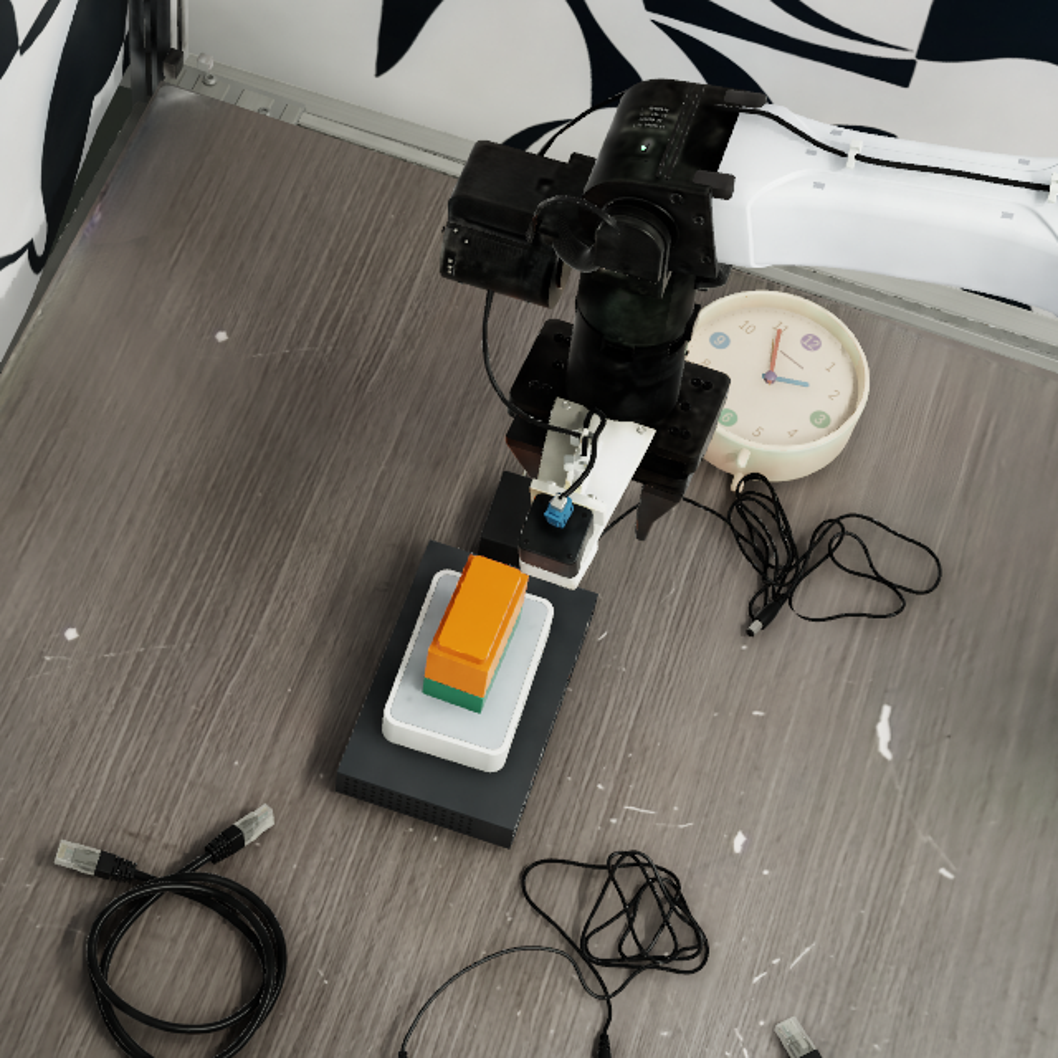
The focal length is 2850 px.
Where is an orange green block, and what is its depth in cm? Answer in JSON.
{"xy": [447, 691], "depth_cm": 152.3}
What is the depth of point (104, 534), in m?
1.624
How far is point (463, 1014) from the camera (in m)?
1.491
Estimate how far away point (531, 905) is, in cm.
152.5
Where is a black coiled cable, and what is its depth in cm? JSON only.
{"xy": [114, 865], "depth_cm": 150.3}
